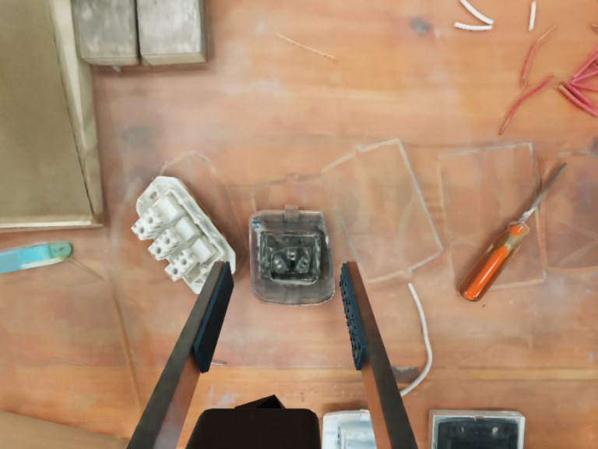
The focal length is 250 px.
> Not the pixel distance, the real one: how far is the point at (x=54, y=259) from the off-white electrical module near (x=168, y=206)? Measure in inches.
Approximately 4.8in
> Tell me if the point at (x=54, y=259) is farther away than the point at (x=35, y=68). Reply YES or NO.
YES
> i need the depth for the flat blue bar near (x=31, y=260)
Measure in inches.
Approximately 8.5in
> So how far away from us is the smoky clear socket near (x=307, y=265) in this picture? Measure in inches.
Approximately 7.5in
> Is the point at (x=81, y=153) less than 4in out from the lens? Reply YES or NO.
NO
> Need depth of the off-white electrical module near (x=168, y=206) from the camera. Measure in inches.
Approximately 7.6in
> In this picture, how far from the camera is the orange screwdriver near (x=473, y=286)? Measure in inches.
Approximately 8.1in
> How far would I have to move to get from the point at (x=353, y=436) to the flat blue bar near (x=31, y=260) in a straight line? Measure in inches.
Approximately 12.5in
